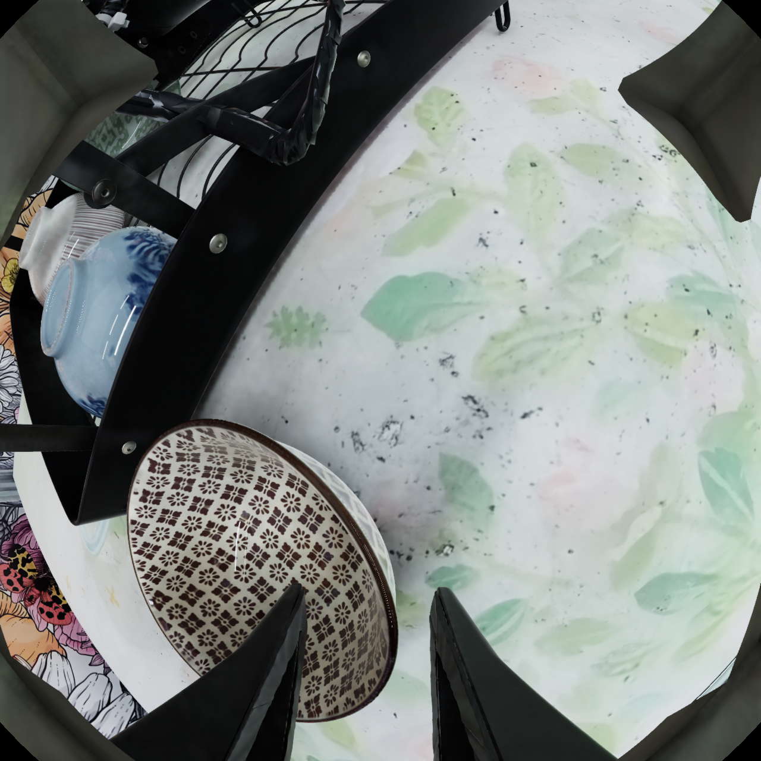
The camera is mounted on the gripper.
How much reach is still needed along the approach axis to get level with the spot at pixel (63,178)? Use centimeters. -> 0.6
How far ahead along the tool axis is the spot at pixel (349,286) from the TCP? Use centimeters. -> 10.2
Q: in the gripper frame, how should the end effector translate to align with the spot at pixel (63,178)? Use centimeters. -> 8.2 left and 12.2 up
Need to align with the spot at pixel (349,286): what's my horizontal and vertical correction? Use centimeters. -> 1.2 left and 8.1 up
By how much, and which way, is the spot at pixel (480,396) off to the side of the gripper? Use centimeters. -> 4.2 right
would 3.7 centimetres of forward travel leave the gripper short of the spot at pixel (480,396) -> Yes.
